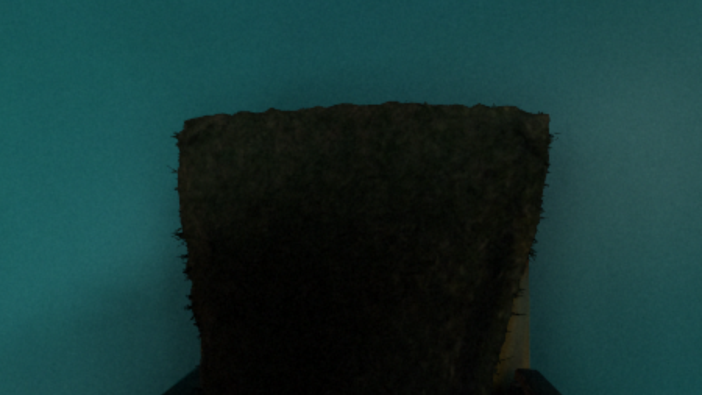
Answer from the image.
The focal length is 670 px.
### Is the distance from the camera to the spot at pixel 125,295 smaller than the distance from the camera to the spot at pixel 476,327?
No

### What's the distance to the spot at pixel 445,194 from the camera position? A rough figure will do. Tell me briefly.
About 9 cm.

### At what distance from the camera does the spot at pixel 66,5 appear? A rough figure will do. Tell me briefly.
Approximately 13 cm.

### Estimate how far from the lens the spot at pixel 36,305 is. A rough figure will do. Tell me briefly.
The camera is 12 cm from the spot at pixel 36,305.

